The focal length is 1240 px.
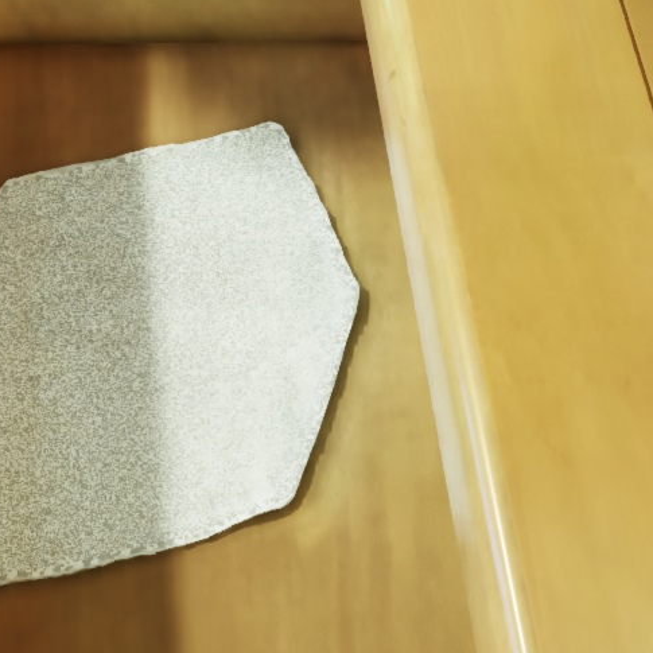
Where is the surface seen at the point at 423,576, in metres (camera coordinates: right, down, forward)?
(0.047, 0.123, 0.617)

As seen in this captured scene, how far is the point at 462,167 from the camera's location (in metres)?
0.427

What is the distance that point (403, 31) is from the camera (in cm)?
45.4

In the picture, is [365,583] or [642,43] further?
[365,583]

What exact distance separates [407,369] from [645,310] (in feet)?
0.888

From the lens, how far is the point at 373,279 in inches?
27.43

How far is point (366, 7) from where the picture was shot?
487 millimetres

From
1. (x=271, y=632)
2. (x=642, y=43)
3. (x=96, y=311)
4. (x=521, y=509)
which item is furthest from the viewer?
(x=96, y=311)

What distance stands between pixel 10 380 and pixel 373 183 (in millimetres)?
242

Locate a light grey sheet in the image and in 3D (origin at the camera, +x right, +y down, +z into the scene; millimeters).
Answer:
(117,373), at (-109, 25, 640)

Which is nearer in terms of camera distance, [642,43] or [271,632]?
[642,43]

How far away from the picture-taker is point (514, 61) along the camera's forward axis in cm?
45.3

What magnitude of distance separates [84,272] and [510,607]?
1.232ft

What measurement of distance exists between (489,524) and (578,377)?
0.057 metres

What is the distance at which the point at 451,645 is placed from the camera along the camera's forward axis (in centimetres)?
60.2

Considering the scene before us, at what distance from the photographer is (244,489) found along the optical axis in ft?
2.035

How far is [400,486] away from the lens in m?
0.638

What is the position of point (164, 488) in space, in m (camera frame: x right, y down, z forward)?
(-0.081, 0.081, 0.614)
